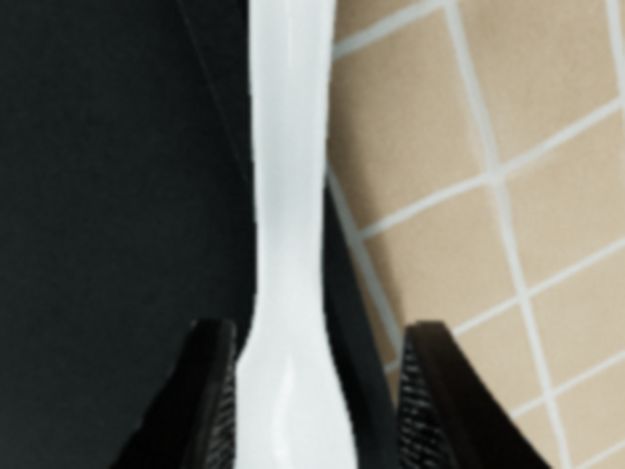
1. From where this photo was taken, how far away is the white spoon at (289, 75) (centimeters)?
12.3
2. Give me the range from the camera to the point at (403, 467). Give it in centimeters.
12.0
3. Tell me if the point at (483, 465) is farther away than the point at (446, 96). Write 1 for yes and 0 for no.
0
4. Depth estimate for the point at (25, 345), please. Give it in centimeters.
15.4
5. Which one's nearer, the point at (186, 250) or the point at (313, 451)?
point at (186, 250)
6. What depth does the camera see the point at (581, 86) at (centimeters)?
17.2
